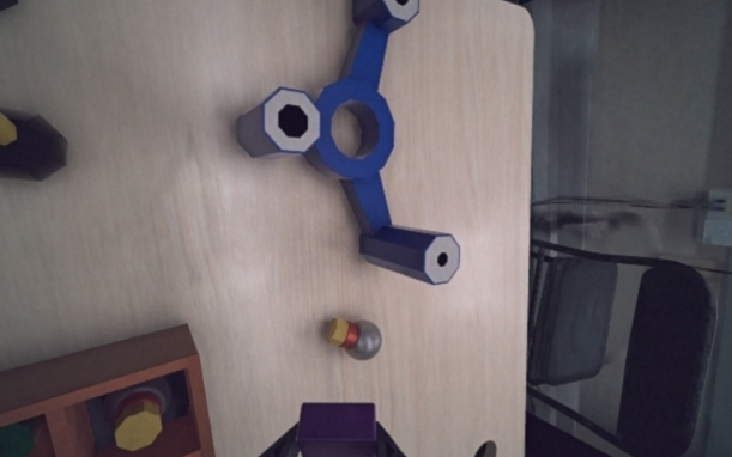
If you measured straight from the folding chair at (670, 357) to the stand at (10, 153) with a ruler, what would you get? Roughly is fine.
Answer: 103 cm
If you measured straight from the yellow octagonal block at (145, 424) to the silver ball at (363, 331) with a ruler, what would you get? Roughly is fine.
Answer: 15 cm
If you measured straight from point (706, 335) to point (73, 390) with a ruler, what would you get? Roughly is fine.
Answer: 97 cm
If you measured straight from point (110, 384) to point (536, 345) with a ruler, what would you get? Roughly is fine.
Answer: 104 cm
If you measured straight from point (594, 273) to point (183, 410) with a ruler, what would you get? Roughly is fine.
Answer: 114 cm
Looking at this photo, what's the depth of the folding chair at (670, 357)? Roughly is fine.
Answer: 73 cm
